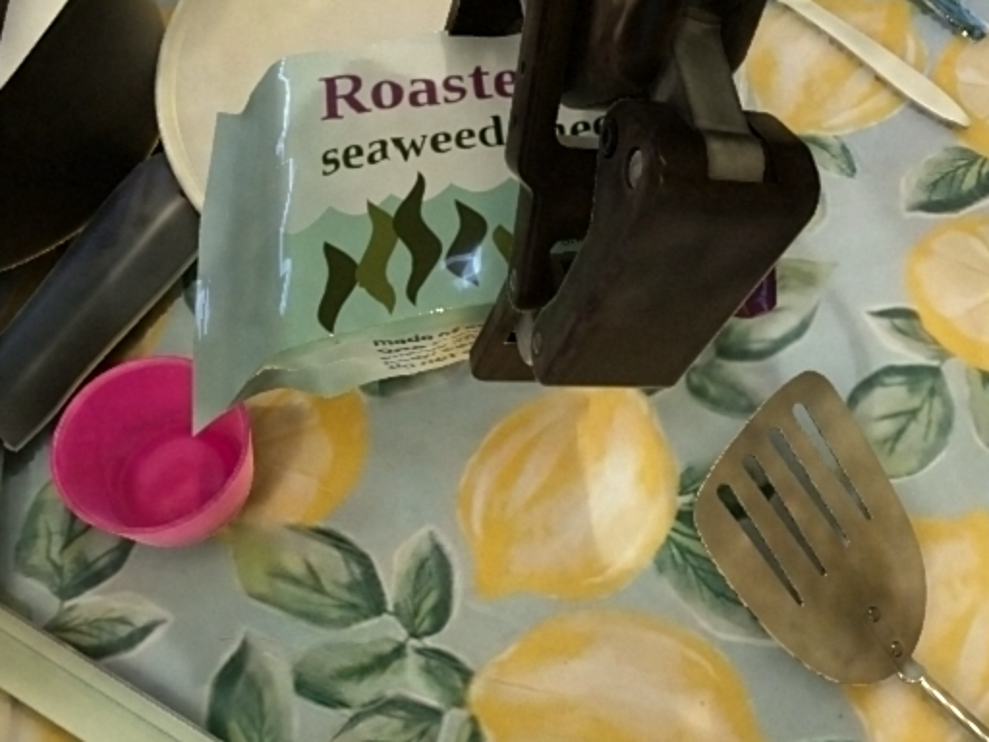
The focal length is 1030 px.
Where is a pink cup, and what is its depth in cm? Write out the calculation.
Location: (134, 466)
Opposite edges: (81, 392), (231, 519)
Size in pixels = √((231 - 81)² + (519 - 392)²) = 197 px
Actual size ≈ 6.0 cm
Depth = focal length × actual size / size in pixels = 1030 × 6.0 / 197 = 31.4 cm
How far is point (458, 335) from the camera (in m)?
0.236
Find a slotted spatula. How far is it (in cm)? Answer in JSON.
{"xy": [850, 613], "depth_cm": 32.1}
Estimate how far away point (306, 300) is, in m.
0.225
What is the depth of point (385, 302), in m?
0.222
